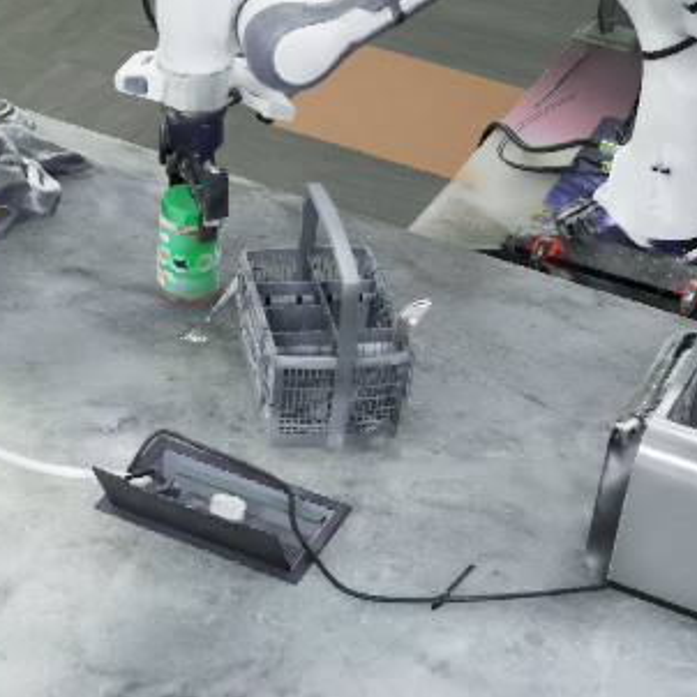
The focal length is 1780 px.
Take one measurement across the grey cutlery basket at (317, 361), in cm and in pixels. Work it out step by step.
Real size ≈ 18.8 cm
Edge pixels: (240, 343), (392, 299)
Size in the image = √((392 − 240)² + (343 − 299)²) = 158 px
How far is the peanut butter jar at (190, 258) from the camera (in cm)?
213.0
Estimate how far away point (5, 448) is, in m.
1.86
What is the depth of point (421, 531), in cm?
181.5
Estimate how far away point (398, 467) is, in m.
1.90
